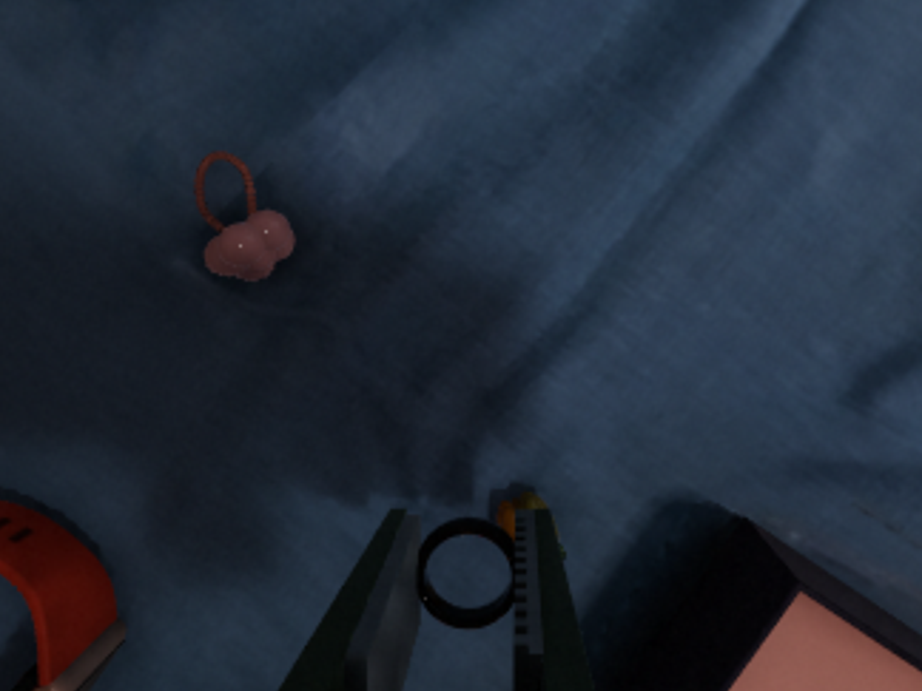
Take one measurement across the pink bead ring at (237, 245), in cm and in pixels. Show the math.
Actual span ≈ 3.2 cm
Edge pixels: (196, 175), (270, 273)
Apparent span = √((270 − 196)² + (273 − 175)²) = 123 px
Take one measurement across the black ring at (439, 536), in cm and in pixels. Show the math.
Actual span ≈ 2.2 cm
Edge pixels: (465, 518), (465, 627)
Apparent span = 627 − 518 = 109 px
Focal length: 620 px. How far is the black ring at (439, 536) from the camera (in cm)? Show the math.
Depth = focal length × actual span ÷ apparent span = 620 × 2.2 ÷ 109 = 12.5 cm
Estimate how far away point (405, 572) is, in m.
0.111
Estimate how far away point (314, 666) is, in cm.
8.0
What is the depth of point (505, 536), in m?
0.124
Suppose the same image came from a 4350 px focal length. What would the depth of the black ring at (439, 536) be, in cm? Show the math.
Depth = focal length × actual span ÷ apparent span = 4350 × 2.2 ÷ 109 = 87.8 cm
